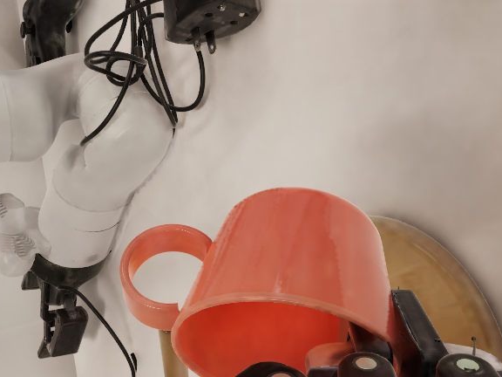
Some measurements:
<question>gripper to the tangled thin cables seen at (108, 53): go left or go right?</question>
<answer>left</answer>
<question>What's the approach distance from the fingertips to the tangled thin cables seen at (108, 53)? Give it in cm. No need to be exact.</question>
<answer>approx. 26 cm</answer>
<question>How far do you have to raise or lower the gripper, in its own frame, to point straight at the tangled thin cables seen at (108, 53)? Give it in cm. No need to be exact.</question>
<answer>6 cm up</answer>
